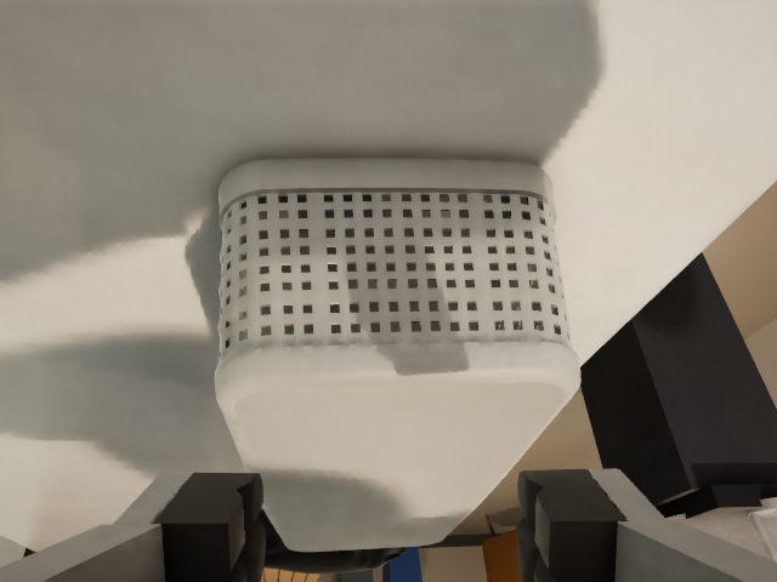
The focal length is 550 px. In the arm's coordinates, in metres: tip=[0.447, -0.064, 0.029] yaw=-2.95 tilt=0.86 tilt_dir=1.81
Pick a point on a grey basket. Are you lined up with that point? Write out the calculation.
Grey basket: pixel (420, 403)
Going straight down, the gripper lands at: (368, 124)
Error right in the picture ≈ 0.008 m
Error up in the picture ≈ -0.031 m
Picture right, in the arm's axes = (cos(yaw), sin(yaw)) = (cos(-2.95), sin(-2.95)) = (-0.982, -0.190)
Picture up, in the arm's axes = (-sin(yaw), cos(yaw)) = (0.190, -0.982)
Move = error right × picture right + error up × picture up = 0.008 × (-0.982, -0.190) + (-0.031) × (0.190, -0.982) = (-0.014, 0.029) m
Goal = tip + move = (0.447, -0.064) + (-0.014, 0.029) = (0.433, -0.035) m
Distance to move = √((-0.014)² + 0.029²) = 0.032 m
Lined up (within 0.02 m)? 0.032 ≥ 0.02, so no
